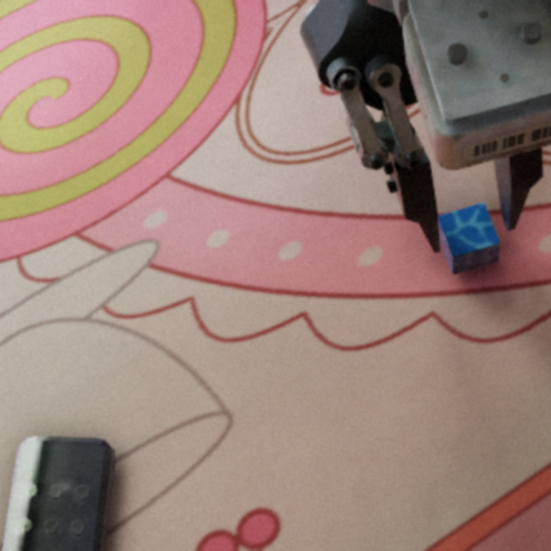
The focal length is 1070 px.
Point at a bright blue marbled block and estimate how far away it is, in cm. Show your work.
Pixel: (478, 245)
Edges: (460, 209), (478, 267)
Size in pixels = sqrt((478 - 460)^2 + (267 - 209)^2) = 61 px
Real size: about 2.6 cm
Distance from the camera = focal length * real size / size in pixels = 1070 * 2.6 / 61 = 45.6 cm
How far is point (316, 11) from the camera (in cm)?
35.3
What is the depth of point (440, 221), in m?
0.438
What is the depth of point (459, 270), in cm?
44.3
